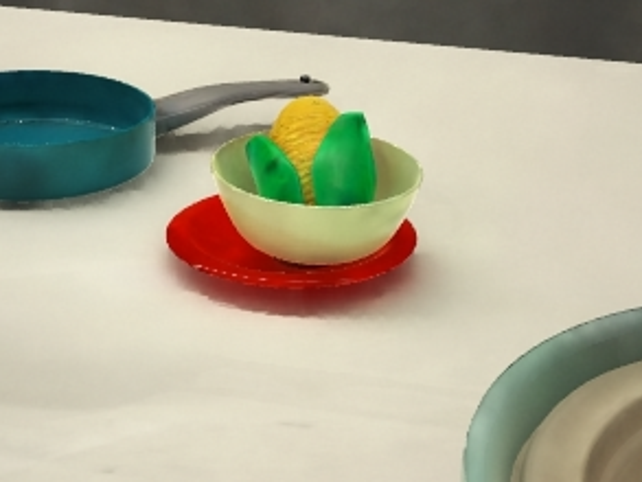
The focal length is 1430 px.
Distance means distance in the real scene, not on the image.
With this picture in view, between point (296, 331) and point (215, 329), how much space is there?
0.029 metres

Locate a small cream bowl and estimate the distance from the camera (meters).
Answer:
(369,226), 0.526 meters

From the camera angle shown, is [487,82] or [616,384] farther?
[487,82]

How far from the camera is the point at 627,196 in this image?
649 mm

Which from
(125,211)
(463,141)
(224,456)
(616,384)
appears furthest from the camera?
(463,141)

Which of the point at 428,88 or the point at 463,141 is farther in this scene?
the point at 428,88

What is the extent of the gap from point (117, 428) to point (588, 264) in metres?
0.219

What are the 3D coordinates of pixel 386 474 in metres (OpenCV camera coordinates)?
(0.019, 0.069, 0.430)

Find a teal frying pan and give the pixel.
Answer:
[79, 156]

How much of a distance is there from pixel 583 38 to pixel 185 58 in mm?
338

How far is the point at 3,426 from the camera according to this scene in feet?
1.470

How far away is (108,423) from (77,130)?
28.3cm

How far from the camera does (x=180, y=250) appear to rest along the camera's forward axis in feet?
1.802

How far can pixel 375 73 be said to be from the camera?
820mm

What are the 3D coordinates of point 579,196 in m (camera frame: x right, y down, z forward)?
(0.116, -0.020, 0.648)

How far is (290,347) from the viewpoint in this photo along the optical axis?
503 mm

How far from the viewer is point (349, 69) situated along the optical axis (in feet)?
2.714

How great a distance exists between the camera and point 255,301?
53.7 centimetres

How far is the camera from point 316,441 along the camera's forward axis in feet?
1.463
